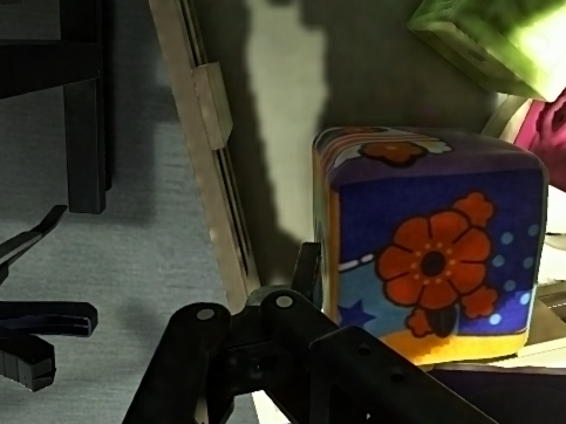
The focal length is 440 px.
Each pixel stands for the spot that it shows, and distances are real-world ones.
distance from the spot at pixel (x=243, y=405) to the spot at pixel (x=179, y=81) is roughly 1185 mm
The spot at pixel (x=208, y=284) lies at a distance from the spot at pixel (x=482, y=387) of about 1016 mm.
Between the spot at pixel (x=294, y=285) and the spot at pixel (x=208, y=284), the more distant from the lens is the spot at pixel (x=208, y=284).
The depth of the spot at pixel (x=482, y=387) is 85 mm.
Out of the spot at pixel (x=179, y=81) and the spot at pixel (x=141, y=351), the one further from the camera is the spot at pixel (x=141, y=351).
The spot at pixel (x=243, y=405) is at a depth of 1202 mm.
